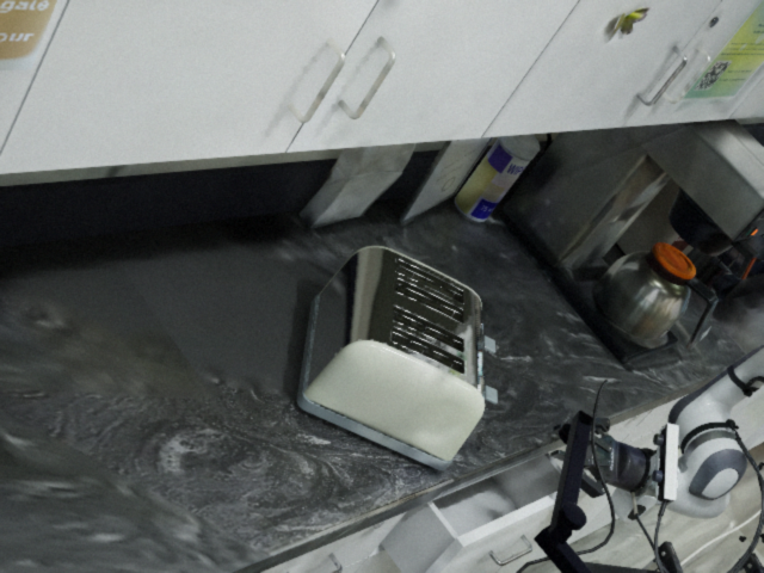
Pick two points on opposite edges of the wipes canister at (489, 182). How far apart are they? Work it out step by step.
Actual size ≈ 8.0 cm
Edges: (474, 171), (505, 194)
Size in the image = √((505 - 474)² + (194 - 171)²) = 39 px
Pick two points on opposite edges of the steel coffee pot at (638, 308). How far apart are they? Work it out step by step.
Actual size ≈ 22.8 cm
Edges: (619, 259), (700, 340)
Size in the image = √((700 - 619)² + (340 - 259)²) = 115 px
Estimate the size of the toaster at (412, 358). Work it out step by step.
Actual size ≈ 33.4 cm
Edges: (309, 312), (497, 396)
Size in the image = √((497 - 309)² + (396 - 312)²) = 206 px
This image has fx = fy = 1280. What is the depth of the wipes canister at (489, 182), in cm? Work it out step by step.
Depth = focal length × actual size / size in the image = 1280 × 8.0 / 39 = 262.6 cm
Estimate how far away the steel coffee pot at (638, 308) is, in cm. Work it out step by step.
Depth = focal length × actual size / size in the image = 1280 × 22.8 / 115 = 253.8 cm
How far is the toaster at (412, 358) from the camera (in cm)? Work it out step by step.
Depth = focal length × actual size / size in the image = 1280 × 33.4 / 206 = 207.5 cm
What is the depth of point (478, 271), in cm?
249.7
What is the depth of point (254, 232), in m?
2.210
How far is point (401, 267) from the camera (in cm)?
205.9
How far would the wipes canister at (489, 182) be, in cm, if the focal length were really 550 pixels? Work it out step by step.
Depth = focal length × actual size / size in the image = 550 × 8.0 / 39 = 112.8 cm
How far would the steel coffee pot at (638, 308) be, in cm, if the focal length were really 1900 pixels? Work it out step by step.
Depth = focal length × actual size / size in the image = 1900 × 22.8 / 115 = 376.7 cm
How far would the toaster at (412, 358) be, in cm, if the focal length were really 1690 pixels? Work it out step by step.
Depth = focal length × actual size / size in the image = 1690 × 33.4 / 206 = 274.0 cm
